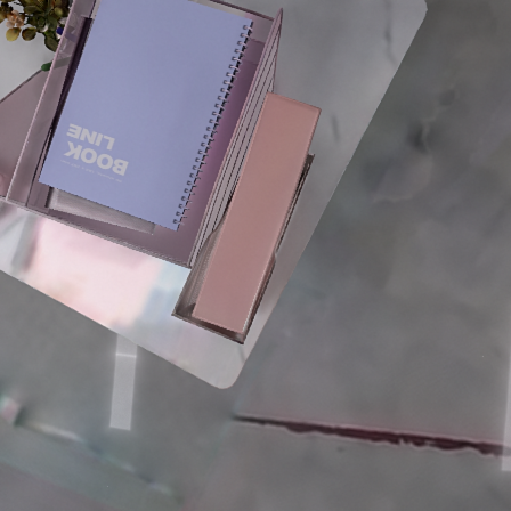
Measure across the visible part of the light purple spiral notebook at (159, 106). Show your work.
Physical size ≈ 18.0 cm
Opposite edges: (75, 76), (215, 126)
Apparent size = √((215 - 75)² + (126 - 76)²) = 149 px
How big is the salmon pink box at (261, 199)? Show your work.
Physical size ≈ 24.2 cm
Opposite edges: (219, 325), (295, 100)
Apparent size = √((295 - 219)² + (325 - 100)²) = 237 px
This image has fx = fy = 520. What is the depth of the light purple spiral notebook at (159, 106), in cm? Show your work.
Depth = focal length · physical size / apparent size = 520 · 18.0 / 149 = 62.8 cm
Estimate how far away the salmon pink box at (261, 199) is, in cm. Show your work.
Depth = focal length · physical size / apparent size = 520 · 24.2 / 237 = 53.1 cm
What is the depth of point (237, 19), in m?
0.605
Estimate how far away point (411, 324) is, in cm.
154.3
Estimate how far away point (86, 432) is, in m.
1.654
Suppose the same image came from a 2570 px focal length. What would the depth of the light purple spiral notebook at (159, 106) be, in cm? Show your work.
Depth = focal length · physical size / apparent size = 2570 · 18.0 / 149 = 310.5 cm
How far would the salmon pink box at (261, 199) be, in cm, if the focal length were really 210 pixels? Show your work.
Depth = focal length · physical size / apparent size = 210 · 24.2 / 237 = 21.4 cm
